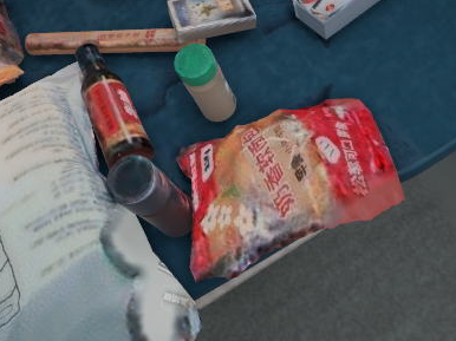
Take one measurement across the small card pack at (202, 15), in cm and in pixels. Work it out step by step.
Real span ≈ 9.1 cm
Opposite edges: (171, 22), (251, 5)
Span in the image = sqrt((251 - 171)^2 + (22 - 5)^2) = 82 px
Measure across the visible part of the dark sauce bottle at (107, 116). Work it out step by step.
Real span ≈ 4.9 cm
Opposite edges: (91, 123), (134, 106)
Span in the image = sqrt((134 - 91)^2 + (123 - 106)^2) = 46 px
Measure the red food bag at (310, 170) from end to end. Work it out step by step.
Real span ≈ 19.8 cm
Opposite edges: (192, 219), (383, 141)
Span in the image = sqrt((383 - 192)^2 + (219 - 141)^2) = 206 px
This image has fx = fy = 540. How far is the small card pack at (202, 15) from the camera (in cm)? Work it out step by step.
Depth = focal length * real span / span in the image = 540 * 9.1 / 82 = 59.9 cm
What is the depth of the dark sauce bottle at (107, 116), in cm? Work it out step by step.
Depth = focal length * real span / span in the image = 540 * 4.9 / 46 = 57.5 cm
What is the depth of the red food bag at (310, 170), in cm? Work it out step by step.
Depth = focal length * real span / span in the image = 540 * 19.8 / 206 = 51.9 cm
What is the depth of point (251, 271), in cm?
121.8
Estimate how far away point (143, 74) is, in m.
0.640
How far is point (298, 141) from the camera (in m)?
0.508
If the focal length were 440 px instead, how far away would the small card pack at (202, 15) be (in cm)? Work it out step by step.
Depth = focal length * real span / span in the image = 440 * 9.1 / 82 = 48.8 cm
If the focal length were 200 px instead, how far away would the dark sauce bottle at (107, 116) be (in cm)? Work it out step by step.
Depth = focal length * real span / span in the image = 200 * 4.9 / 46 = 21.3 cm
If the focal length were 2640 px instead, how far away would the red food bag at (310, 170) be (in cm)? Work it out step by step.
Depth = focal length * real span / span in the image = 2640 * 19.8 / 206 = 253.7 cm
